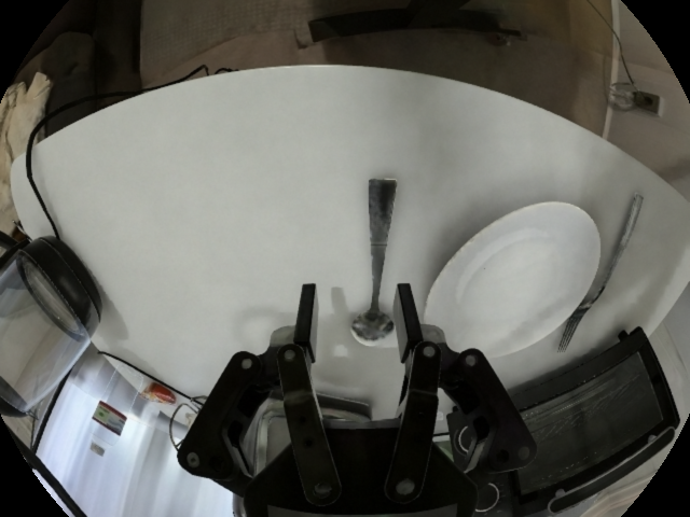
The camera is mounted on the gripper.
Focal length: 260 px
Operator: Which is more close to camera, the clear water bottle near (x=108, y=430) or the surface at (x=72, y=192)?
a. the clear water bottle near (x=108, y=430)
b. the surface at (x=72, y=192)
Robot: b. the surface at (x=72, y=192)
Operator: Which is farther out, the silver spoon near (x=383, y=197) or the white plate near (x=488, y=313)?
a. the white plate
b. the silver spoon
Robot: a. the white plate
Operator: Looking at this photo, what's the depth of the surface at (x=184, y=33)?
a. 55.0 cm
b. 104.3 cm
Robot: a. 55.0 cm
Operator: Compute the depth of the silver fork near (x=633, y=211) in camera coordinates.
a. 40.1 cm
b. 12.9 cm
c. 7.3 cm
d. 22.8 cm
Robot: b. 12.9 cm
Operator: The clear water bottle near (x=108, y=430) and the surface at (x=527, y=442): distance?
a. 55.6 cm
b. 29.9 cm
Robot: a. 55.6 cm
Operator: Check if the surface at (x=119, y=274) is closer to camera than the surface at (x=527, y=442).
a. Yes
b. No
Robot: b. No
